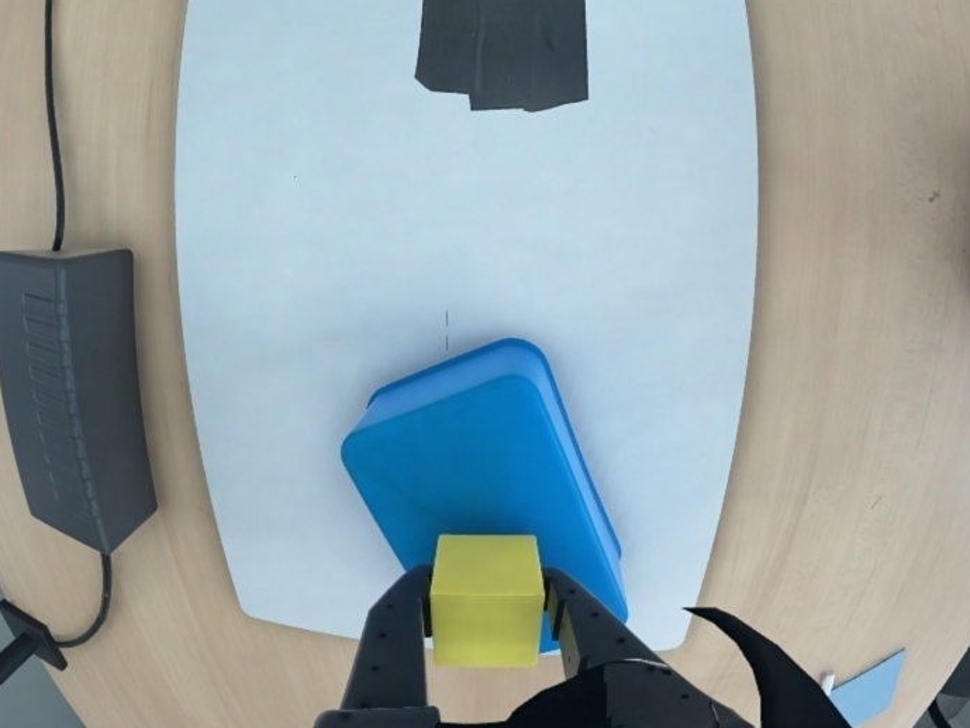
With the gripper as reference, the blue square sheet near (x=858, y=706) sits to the right.
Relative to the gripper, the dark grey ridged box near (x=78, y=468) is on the left.
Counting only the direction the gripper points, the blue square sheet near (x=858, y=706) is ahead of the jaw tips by three centimetres.
